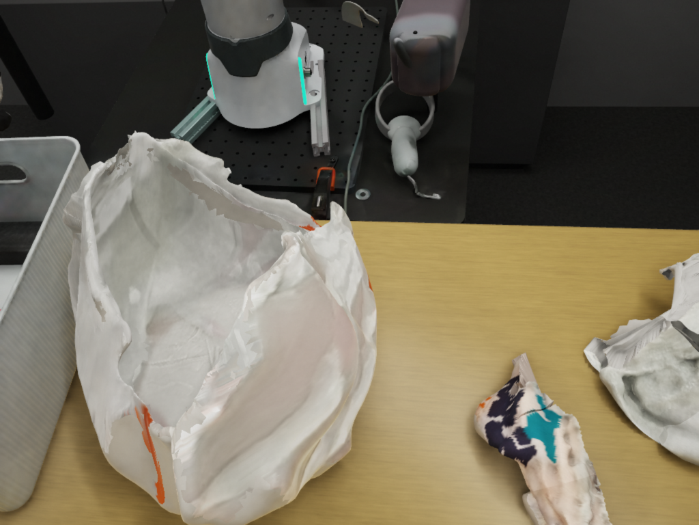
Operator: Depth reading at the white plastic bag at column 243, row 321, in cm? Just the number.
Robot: 45.5
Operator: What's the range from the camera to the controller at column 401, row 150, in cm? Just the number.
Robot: 86.1
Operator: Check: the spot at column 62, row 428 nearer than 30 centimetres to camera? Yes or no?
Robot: no
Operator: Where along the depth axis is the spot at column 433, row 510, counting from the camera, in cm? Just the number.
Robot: 55.8
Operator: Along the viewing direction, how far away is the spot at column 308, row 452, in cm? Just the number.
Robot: 49.7
